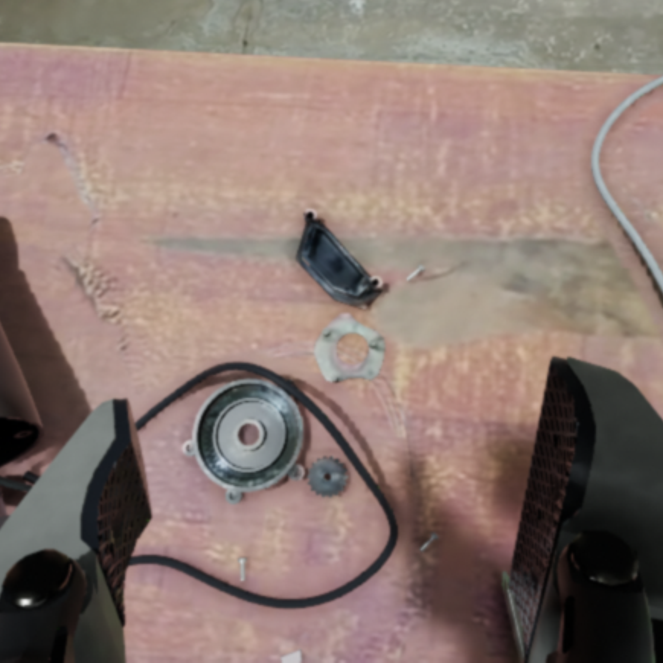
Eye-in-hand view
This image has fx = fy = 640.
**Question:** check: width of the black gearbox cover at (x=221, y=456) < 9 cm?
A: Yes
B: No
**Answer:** A

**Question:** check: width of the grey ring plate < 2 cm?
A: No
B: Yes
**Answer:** A

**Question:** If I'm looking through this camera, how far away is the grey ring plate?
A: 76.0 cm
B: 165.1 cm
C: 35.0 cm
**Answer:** C

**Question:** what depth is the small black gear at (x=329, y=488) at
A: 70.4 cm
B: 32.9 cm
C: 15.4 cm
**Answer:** B

